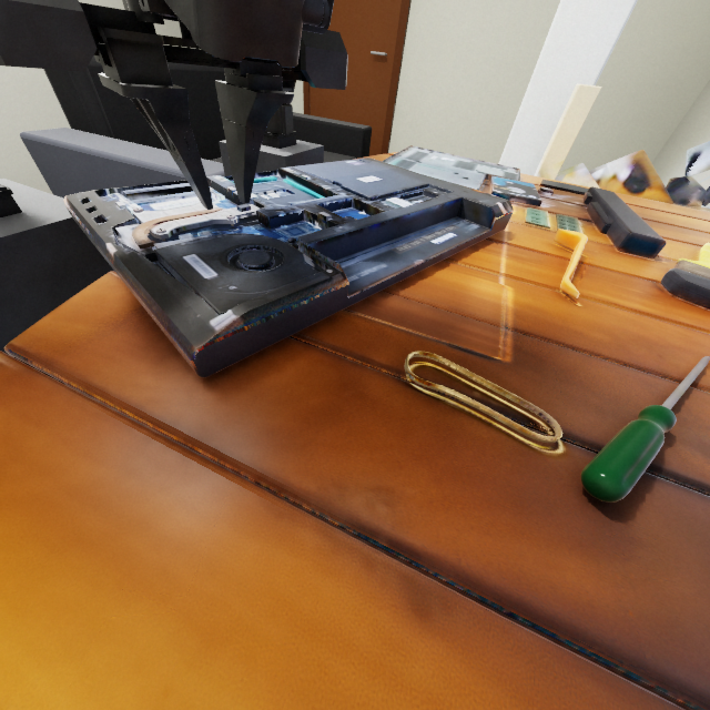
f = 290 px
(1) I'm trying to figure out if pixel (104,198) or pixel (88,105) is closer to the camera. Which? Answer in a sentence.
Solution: That would be pixel (104,198).
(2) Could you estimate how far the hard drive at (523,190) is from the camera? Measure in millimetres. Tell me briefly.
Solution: 453 mm or so.
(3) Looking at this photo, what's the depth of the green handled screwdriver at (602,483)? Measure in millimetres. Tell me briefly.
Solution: 116 mm.
